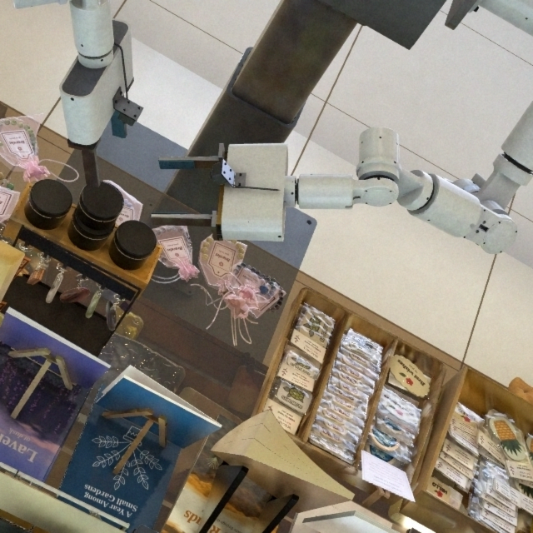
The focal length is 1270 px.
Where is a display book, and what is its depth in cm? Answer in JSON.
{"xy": [276, 472], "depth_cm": 166.2}
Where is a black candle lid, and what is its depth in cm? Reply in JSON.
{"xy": [98, 199], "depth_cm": 190.9}
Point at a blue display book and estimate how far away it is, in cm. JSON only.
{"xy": [151, 395], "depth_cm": 168.2}
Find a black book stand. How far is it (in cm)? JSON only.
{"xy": [226, 481], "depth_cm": 177.3}
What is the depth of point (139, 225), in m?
1.978
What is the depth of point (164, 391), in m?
1.686
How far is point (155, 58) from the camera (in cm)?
344.6
